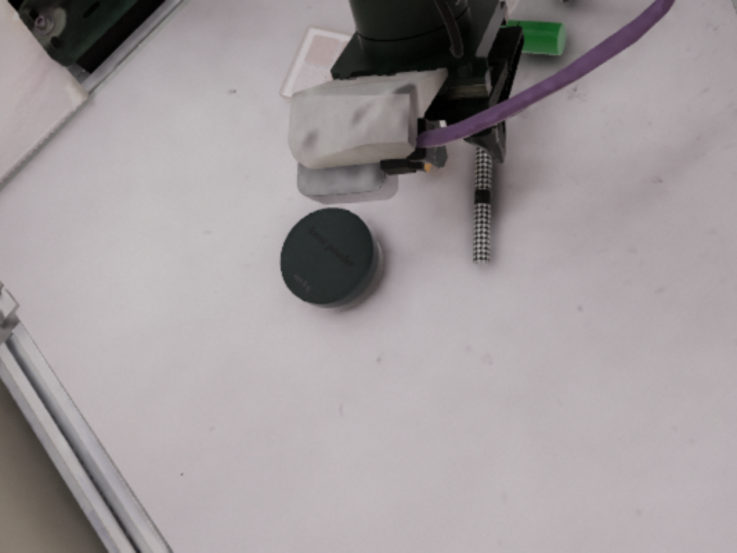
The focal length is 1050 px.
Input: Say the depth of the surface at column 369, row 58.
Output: 51.4 centimeters
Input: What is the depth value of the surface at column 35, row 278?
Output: 75.4 centimeters
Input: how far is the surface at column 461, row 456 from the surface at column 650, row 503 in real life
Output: 10.9 centimeters
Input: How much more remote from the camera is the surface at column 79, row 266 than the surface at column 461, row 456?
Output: 13.8 centimeters
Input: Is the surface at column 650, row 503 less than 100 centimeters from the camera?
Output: yep
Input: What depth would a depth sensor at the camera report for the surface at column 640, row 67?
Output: 63.3 centimeters
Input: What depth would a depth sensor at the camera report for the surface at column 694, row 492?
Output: 55.4 centimeters
